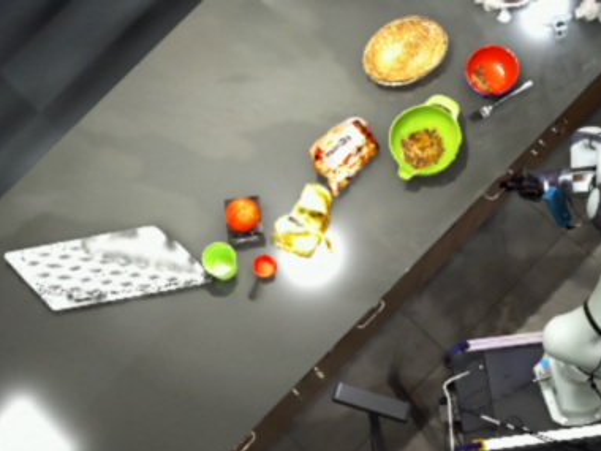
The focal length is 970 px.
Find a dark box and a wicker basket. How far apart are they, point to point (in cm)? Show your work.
Dark box: pixel (239, 220), depth ≈ 252.8 cm
Wicker basket: pixel (394, 62), depth ≈ 267.8 cm
Difference across the image ≈ 61.8 cm
Depth difference = 267.8 - 252.8 = 15.0 cm
Total distance = √(difference across the image² + depth difference²) = √(61.8² + 15.0²) = 63.6 cm
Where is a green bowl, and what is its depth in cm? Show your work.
Location: (418, 116)
Edges: (390, 150), (458, 126)
Span in the image = √((458 - 390)² + (150 - 126)²) = 72 px
Actual span ≈ 18.7 cm
Distance = focal length × actual span / span in the image = 970 × 18.7 / 72 = 251.9 cm
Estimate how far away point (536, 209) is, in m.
3.490
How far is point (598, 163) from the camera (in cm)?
225.5
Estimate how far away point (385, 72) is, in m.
2.678
